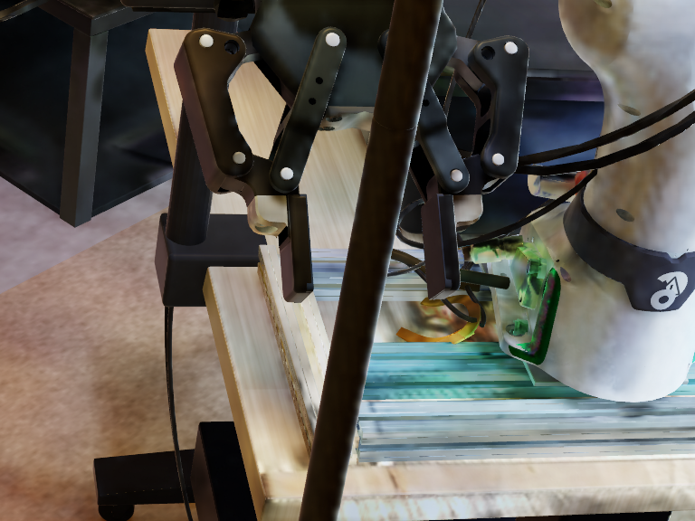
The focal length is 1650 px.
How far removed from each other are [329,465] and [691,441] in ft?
2.601

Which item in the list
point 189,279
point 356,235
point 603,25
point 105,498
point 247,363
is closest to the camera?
point 356,235

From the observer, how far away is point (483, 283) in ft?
4.450

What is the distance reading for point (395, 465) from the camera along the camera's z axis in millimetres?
1314

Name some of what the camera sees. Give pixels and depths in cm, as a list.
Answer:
- floor lamp [321,501]: 65.9 cm

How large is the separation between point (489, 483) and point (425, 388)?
0.346 feet

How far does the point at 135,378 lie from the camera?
2452mm

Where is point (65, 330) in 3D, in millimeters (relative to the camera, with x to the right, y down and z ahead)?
(-432, 108, 2516)

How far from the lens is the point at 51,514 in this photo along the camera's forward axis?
7.211 feet

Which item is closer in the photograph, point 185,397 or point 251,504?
point 251,504

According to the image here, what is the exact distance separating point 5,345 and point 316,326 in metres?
1.188

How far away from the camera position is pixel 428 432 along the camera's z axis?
1.301 meters

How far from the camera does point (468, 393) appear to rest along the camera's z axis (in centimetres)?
139.2

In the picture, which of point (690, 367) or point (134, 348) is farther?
point (134, 348)

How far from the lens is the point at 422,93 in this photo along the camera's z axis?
1.829 feet

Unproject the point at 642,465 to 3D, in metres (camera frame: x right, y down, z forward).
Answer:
(0.244, 0.169, 1.366)

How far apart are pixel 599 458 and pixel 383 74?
0.863 meters

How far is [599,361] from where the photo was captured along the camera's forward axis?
4.369 ft
